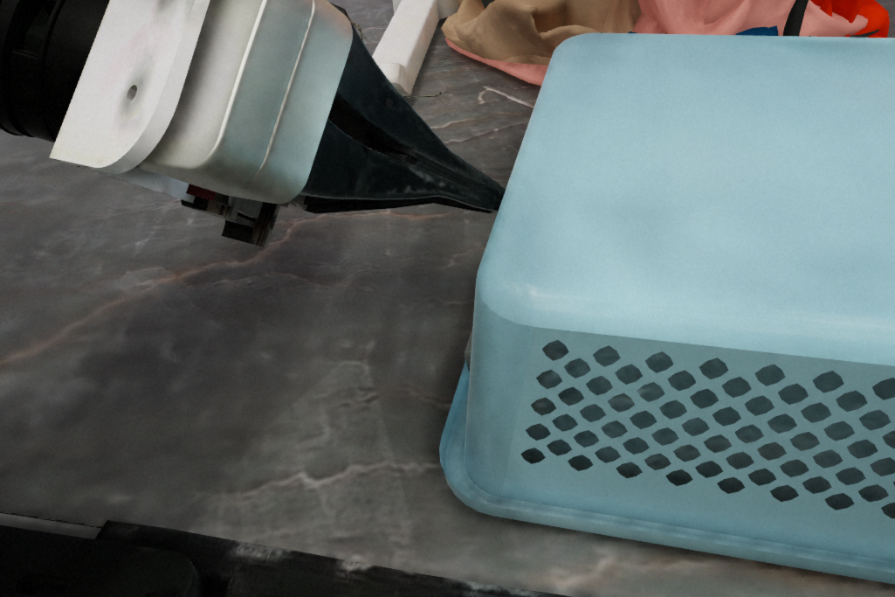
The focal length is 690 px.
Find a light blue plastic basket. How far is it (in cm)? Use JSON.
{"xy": [814, 219], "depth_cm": 20.0}
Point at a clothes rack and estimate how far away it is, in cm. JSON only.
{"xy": [405, 31], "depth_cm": 52.2}
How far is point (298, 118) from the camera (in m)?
0.133
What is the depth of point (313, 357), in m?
0.291
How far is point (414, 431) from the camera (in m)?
0.257
